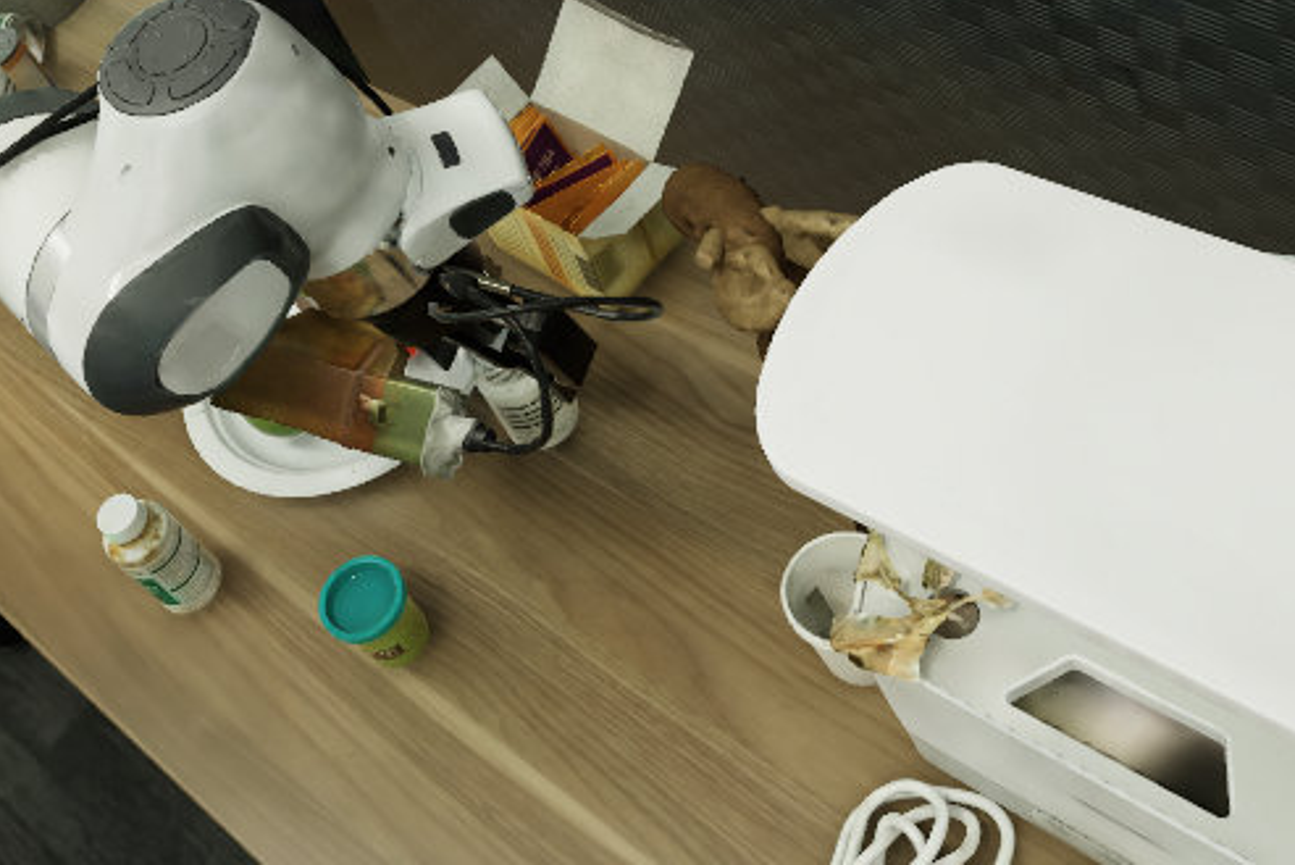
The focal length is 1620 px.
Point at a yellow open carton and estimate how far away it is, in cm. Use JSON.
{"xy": [613, 95], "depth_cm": 98.5}
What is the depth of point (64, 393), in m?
1.137
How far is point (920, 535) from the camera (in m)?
0.521
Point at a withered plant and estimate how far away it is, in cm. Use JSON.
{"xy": [902, 648], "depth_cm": 66.6}
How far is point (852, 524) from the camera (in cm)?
87.4
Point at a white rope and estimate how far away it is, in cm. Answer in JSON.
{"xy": [891, 792], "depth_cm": 77.4}
